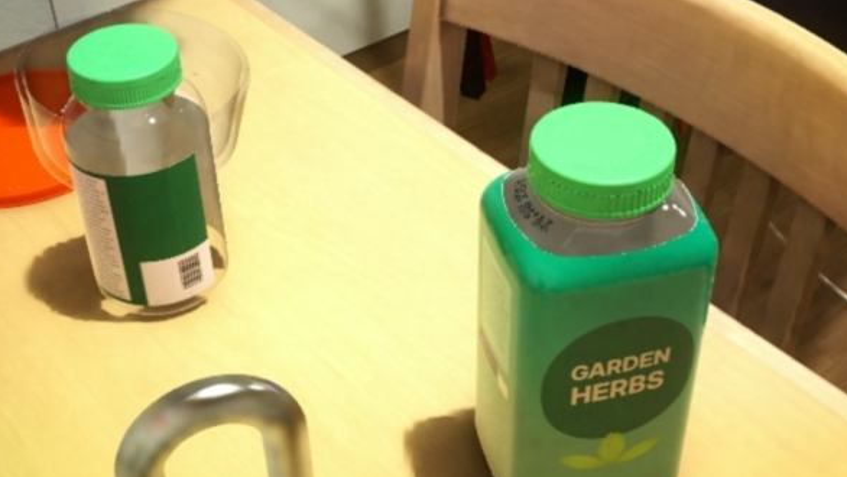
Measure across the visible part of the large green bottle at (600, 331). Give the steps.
Actual size ≈ 10.2 cm
Edges: (476, 329), (703, 334)
Size in the image = √((703 − 476)² + (334 − 329)²) = 227 px
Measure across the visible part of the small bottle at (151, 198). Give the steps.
Actual size ≈ 7.8 cm
Edges: (79, 210), (219, 188)
Size in the image = √((219 − 79)² + (210 − 188)²) = 142 px
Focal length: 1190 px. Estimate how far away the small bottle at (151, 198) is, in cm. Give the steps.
Depth = focal length × actual size ÷ size in the image = 1190 × 7.8 ÷ 142 = 65.4 cm
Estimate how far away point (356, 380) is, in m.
0.65
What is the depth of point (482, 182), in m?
0.78
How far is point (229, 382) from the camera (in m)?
0.22
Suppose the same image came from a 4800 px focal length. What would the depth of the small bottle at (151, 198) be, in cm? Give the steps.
Depth = focal length × actual size ÷ size in the image = 4800 × 7.8 ÷ 142 = 263.7 cm
